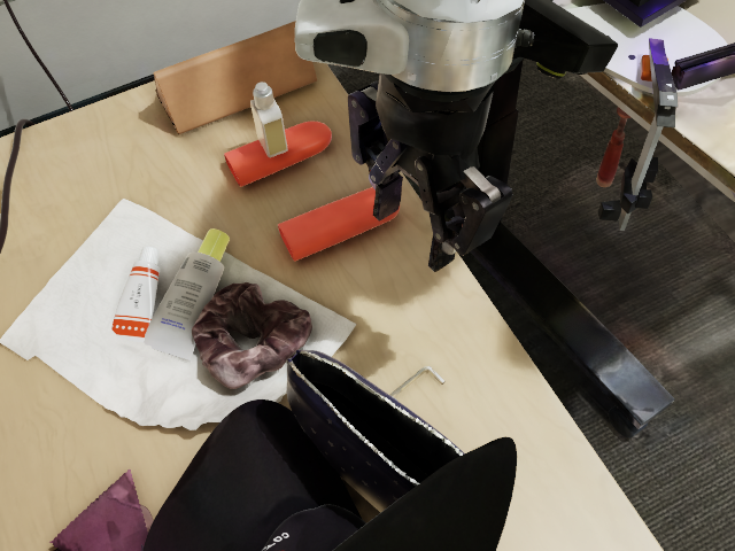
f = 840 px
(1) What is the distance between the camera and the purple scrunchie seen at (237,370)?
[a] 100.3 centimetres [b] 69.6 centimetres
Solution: b
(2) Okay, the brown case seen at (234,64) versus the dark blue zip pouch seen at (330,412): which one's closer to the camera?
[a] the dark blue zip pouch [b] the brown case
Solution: a
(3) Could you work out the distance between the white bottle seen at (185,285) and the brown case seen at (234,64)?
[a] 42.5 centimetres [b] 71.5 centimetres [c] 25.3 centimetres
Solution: c
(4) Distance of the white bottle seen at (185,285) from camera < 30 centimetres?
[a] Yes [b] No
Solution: b
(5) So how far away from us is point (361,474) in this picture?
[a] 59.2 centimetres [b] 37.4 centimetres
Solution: a
